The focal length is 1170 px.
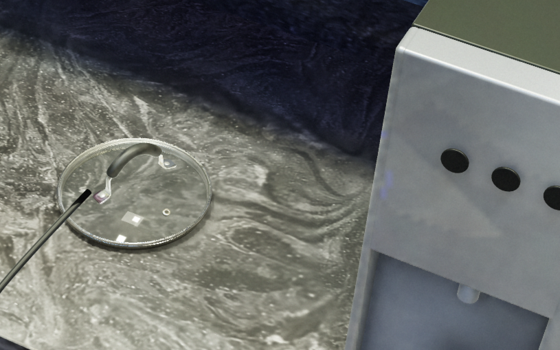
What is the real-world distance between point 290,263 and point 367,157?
19.5cm

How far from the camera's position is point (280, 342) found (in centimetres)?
115.1

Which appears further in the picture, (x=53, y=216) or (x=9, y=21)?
(x=9, y=21)

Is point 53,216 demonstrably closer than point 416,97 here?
No

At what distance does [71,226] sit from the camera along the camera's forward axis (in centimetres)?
123.2

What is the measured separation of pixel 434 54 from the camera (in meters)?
0.825

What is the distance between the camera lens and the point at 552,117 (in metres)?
0.805

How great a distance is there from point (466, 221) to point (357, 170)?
0.449 metres

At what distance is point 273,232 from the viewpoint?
1.260 metres

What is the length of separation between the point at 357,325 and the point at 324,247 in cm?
22.5

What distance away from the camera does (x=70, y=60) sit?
1451 mm

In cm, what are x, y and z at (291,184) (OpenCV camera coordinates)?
(1.3, 1.1, 131.7)

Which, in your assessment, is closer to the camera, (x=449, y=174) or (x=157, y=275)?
(x=449, y=174)

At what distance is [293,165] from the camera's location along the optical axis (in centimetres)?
134.1

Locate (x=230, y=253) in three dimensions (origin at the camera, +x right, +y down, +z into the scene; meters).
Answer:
(-0.052, 0.082, 1.233)

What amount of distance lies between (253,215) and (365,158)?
16.5 cm

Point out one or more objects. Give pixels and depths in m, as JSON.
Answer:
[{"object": "glass pot lid", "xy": [137, 172], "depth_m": 1.270}]

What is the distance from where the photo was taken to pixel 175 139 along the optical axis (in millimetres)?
1359
